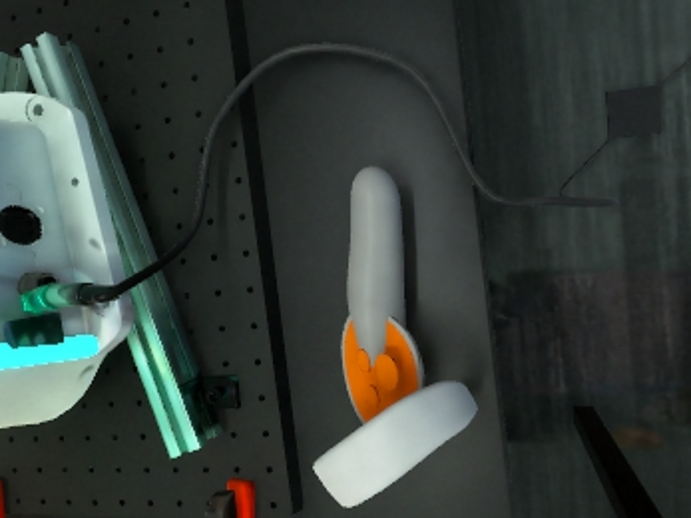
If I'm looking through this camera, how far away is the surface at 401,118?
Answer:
27.3 cm.
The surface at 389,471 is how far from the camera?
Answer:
19.3 cm.
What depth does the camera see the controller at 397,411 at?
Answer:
19.7 cm.
